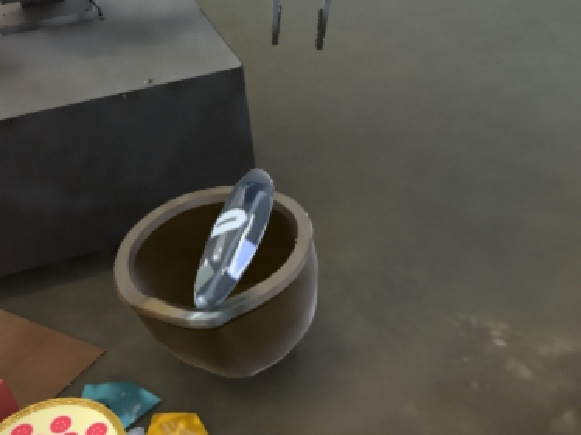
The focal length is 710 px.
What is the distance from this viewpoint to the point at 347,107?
163.2 centimetres

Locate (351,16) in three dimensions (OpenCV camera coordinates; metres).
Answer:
(0.180, -0.590, 2.082)

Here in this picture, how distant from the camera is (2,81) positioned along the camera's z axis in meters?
1.120

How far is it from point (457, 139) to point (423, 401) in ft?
2.279

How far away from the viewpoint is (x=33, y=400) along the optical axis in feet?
3.293

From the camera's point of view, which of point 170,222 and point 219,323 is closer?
point 219,323

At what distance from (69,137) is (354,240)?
19.81 inches

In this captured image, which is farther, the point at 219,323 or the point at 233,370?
the point at 233,370

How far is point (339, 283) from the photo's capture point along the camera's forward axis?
1.154 metres

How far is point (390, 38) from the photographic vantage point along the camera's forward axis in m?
1.933

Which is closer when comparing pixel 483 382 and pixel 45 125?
pixel 483 382

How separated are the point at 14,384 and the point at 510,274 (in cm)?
77.4

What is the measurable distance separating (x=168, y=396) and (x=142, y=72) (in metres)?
0.494

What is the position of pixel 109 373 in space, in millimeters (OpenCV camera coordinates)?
(-263, 227, 1037)

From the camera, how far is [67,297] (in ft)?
3.867

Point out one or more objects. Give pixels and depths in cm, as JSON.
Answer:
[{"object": "yellow wrapper", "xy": [188, 434], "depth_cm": 92.8}]

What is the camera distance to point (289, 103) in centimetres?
167.2

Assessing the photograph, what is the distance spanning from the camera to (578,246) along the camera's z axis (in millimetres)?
1181
